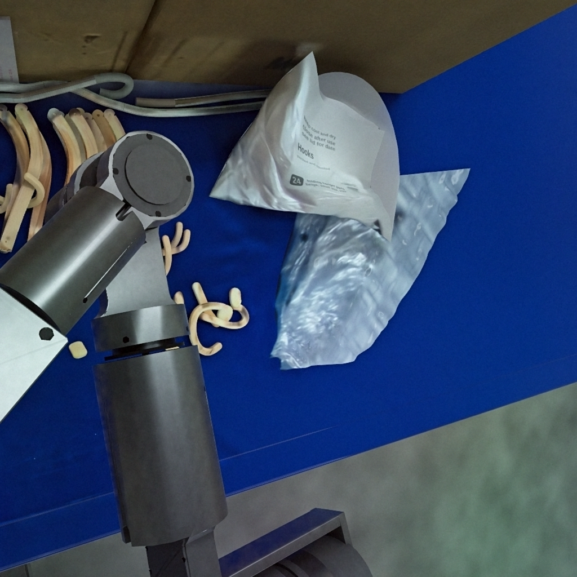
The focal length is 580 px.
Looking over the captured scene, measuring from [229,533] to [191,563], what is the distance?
1195mm

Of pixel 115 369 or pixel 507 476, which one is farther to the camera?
pixel 507 476

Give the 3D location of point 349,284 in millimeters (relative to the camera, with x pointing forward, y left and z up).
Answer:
(675, -70, 4)

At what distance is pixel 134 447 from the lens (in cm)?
35.2

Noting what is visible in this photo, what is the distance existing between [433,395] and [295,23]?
1.587ft

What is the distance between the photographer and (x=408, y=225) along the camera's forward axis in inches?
27.87

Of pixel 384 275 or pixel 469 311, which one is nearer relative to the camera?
pixel 384 275

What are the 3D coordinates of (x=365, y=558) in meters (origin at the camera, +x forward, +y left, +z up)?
(1.655, -0.218, -0.766)

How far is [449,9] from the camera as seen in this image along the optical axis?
47.1cm

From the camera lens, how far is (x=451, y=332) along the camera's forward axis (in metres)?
0.755

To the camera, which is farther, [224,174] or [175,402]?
[224,174]

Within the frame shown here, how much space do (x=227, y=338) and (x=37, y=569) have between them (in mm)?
978

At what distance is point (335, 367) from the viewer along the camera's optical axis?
0.679 meters

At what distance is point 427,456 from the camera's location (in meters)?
1.738

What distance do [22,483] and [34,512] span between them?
1.22 inches

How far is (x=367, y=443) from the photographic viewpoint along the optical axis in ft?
2.332

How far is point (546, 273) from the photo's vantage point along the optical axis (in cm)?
82.9
